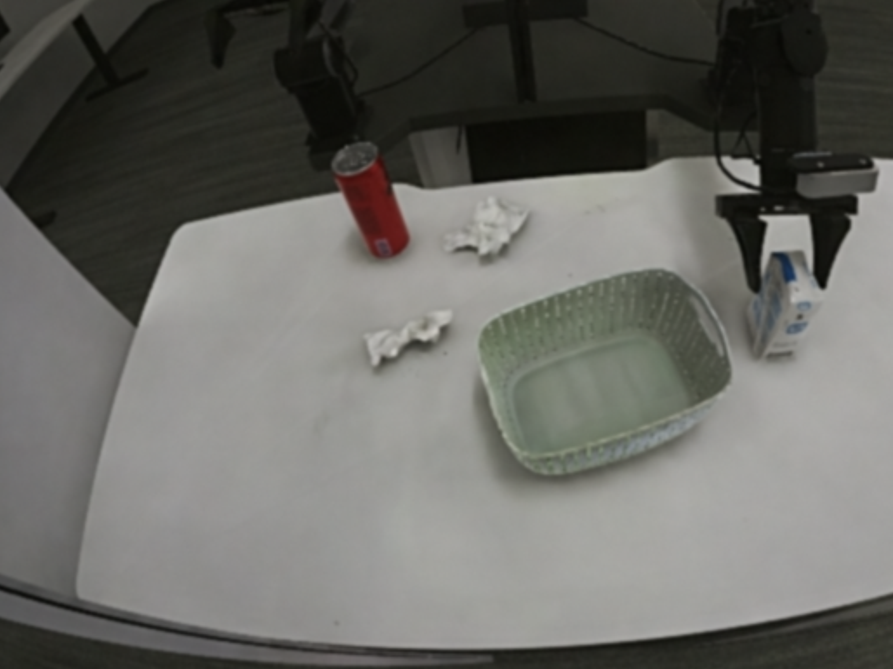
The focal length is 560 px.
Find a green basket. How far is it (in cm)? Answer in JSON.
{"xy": [548, 402], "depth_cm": 55.7}
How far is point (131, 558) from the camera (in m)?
0.507
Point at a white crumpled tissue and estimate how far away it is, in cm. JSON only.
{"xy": [476, 233], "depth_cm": 65.7}
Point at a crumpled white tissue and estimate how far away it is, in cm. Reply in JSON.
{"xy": [490, 209], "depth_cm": 68.4}
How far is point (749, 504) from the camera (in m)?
0.485
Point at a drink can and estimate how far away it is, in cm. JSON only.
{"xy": [365, 181], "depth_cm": 56.8}
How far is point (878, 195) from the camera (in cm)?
66.8
